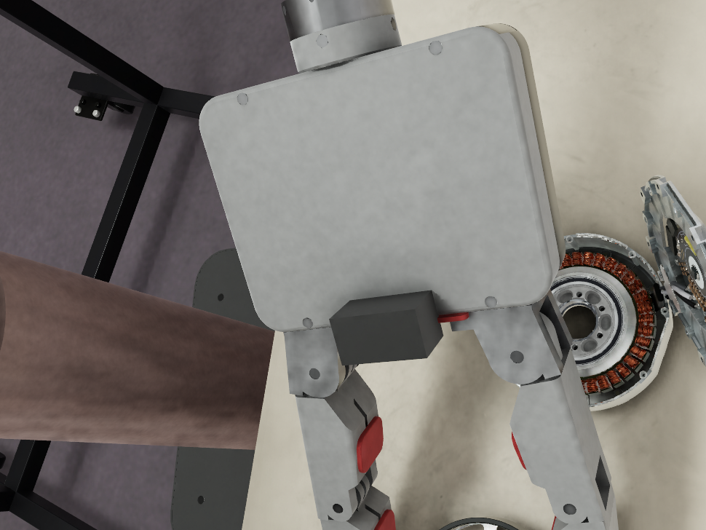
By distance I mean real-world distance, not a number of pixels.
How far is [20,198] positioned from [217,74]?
0.614 meters

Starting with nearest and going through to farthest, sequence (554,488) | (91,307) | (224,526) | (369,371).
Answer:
(554,488)
(369,371)
(91,307)
(224,526)

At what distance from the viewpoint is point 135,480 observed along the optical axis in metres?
1.553

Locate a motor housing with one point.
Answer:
(696, 269)

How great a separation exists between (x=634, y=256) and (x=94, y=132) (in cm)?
167.5

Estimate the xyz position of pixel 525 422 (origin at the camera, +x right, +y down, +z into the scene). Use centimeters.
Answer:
(7.7, 7.0, 33.3)

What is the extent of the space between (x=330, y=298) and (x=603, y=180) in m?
0.194

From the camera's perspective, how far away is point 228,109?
34.0 cm

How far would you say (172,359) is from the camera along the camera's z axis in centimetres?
74.4

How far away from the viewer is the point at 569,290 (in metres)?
0.414

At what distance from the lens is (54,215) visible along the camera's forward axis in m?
1.851

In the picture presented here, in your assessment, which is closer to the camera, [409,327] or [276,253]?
[409,327]

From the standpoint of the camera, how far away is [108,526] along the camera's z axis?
1.557 meters

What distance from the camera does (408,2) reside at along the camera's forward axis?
0.540 metres

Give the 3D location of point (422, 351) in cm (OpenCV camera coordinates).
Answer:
(2.9, 3.6, 31.4)

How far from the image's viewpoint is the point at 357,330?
0.323 meters

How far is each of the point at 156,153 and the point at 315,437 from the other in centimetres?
146.4

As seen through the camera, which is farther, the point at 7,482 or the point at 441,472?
the point at 7,482
